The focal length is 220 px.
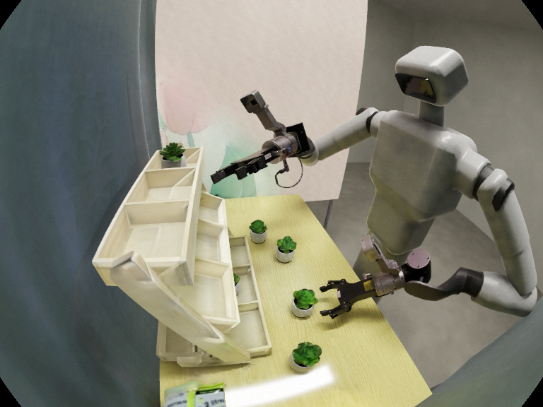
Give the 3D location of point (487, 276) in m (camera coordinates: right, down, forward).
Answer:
(0.491, 0.166, 0.314)

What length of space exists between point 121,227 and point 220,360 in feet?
1.145

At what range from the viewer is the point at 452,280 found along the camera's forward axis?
1.163ft

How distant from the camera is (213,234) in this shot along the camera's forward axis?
1.801 ft

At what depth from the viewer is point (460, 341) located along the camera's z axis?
3.179ft

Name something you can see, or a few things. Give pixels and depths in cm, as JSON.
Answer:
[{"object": "green succulent", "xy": [299, 302], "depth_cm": 53.4}, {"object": "light wooden rack", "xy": [186, 282], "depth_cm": 25.5}]

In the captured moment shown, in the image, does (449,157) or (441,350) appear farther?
(441,350)

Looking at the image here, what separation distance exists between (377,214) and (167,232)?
560 millimetres

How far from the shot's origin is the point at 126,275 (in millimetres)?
211

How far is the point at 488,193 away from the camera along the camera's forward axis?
0.287m

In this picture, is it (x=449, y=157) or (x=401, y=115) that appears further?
(x=401, y=115)

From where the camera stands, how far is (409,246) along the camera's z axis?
548 mm

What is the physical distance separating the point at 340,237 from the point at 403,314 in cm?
90.6

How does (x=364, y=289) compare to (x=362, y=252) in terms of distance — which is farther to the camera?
(x=362, y=252)

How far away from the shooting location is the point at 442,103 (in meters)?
0.343

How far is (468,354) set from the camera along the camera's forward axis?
86.4cm

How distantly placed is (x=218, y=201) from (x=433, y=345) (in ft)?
5.339

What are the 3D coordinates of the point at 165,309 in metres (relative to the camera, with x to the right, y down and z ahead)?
(-0.145, 0.144, 0.255)
